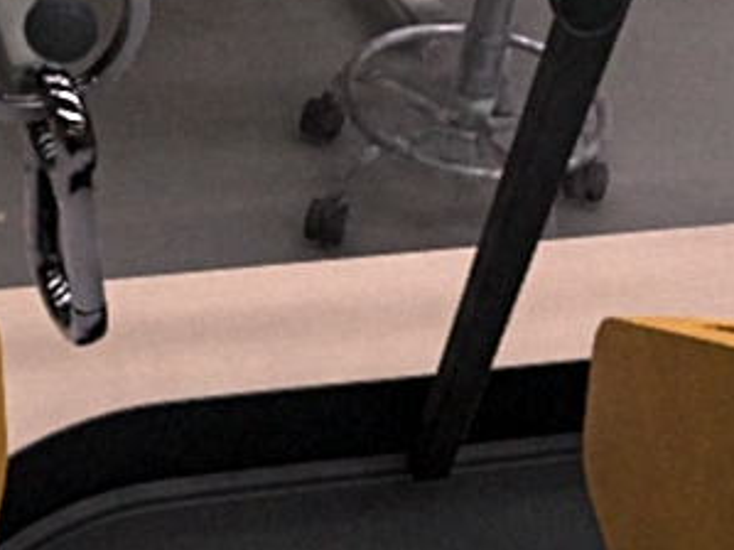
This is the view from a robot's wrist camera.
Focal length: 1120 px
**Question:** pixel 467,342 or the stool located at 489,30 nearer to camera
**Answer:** Pixel 467,342.

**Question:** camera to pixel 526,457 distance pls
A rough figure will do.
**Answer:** 32 cm.

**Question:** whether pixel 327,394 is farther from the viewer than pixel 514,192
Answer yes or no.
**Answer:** Yes.

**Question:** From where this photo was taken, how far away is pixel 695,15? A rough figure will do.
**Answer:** 187 cm.

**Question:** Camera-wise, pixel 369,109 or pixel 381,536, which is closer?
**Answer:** Pixel 381,536.

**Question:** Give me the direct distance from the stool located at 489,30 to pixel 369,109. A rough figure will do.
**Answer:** 32 cm.

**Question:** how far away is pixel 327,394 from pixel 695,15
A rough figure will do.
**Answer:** 173 cm.

